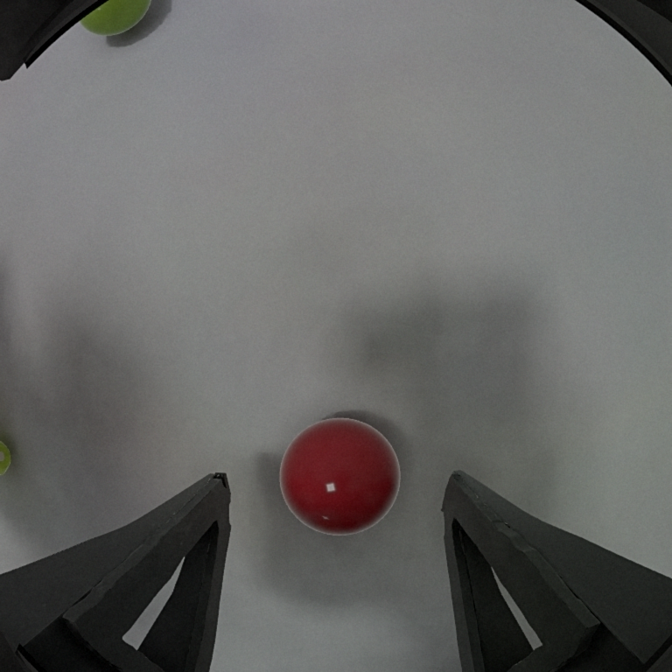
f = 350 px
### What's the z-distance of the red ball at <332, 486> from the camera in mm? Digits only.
81

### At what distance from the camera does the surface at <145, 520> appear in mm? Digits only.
58

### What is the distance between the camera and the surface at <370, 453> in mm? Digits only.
87

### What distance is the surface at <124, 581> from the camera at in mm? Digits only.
38

